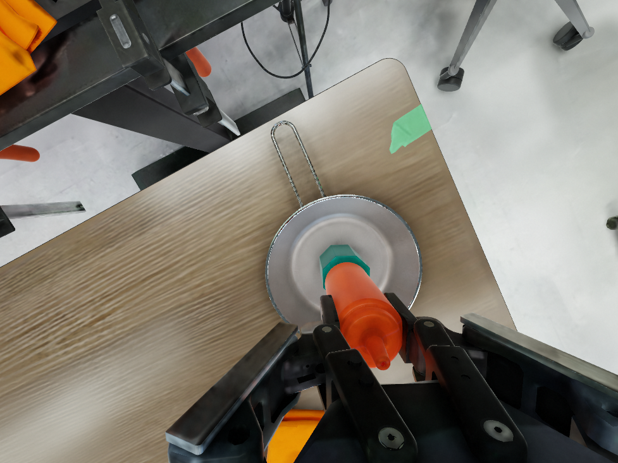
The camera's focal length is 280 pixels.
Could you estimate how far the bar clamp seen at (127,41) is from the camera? 15.6 cm
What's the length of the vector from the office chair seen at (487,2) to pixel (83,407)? 113.7 cm
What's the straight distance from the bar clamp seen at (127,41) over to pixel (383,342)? 21.1 cm
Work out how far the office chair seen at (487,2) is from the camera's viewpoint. 72.7 cm
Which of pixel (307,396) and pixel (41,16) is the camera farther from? Pixel (307,396)
